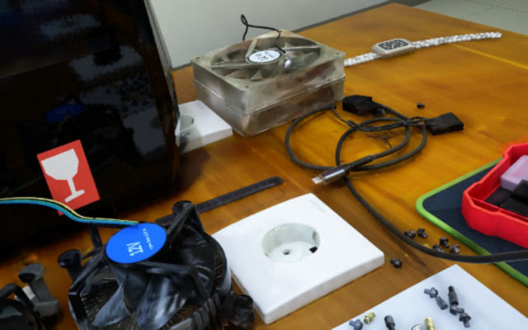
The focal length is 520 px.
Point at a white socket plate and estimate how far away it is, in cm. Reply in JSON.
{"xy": [296, 271], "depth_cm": 31.4}
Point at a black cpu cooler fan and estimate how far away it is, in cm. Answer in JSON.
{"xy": [178, 280], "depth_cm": 28.8}
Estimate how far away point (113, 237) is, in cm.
29.5
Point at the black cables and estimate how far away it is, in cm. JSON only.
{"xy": [369, 110], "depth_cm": 48.5}
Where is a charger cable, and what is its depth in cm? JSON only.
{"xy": [519, 256], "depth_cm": 21.9}
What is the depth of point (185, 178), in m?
0.45
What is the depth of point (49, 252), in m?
0.39
